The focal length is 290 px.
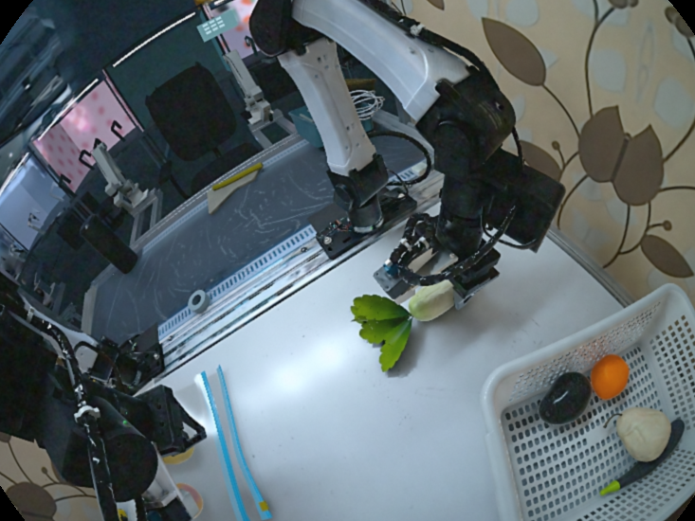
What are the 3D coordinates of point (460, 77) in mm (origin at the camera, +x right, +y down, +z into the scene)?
(92, -151, 188)

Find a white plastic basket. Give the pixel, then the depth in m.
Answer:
(502,484), 0.171 m

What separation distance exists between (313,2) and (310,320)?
433 mm

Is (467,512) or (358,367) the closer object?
(467,512)

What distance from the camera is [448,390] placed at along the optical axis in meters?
0.334

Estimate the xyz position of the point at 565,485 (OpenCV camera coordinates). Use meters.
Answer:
(0.270, 0.278, 0.198)

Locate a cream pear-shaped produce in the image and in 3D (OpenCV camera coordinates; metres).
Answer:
(629, 426), at (0.340, 0.199, 0.178)

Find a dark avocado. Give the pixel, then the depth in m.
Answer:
(567, 402), 0.225 m

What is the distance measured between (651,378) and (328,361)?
51.2cm

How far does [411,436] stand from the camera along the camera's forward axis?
0.312m

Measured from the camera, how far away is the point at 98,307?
677 millimetres

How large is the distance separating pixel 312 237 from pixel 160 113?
1.565 meters

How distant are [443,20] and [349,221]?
453 mm

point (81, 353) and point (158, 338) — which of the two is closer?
point (81, 353)

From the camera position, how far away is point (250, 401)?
1.299 feet

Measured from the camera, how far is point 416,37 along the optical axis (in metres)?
0.185

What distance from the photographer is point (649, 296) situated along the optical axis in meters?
0.208

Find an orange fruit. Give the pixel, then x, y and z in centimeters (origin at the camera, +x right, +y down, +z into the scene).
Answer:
(613, 377), at (32.8, 14.2, 22.0)

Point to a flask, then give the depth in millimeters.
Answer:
(99, 237), 603 millimeters

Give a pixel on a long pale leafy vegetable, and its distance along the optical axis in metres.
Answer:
(369,309), 0.380 metres

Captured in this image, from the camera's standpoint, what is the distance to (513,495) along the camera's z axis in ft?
0.530

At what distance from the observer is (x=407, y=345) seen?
15.31 inches

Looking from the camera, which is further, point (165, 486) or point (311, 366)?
point (311, 366)
